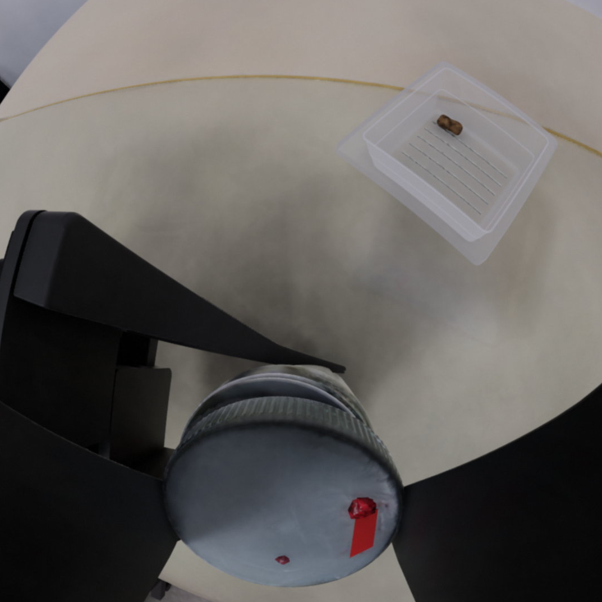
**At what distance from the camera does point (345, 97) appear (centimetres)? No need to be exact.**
21 cm

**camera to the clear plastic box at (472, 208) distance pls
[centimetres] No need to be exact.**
18 cm

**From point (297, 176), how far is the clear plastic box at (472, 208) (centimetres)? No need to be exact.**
12 cm

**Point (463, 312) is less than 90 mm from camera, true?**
no

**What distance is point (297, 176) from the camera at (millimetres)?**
203 mm

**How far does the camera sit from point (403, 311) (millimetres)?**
178 mm

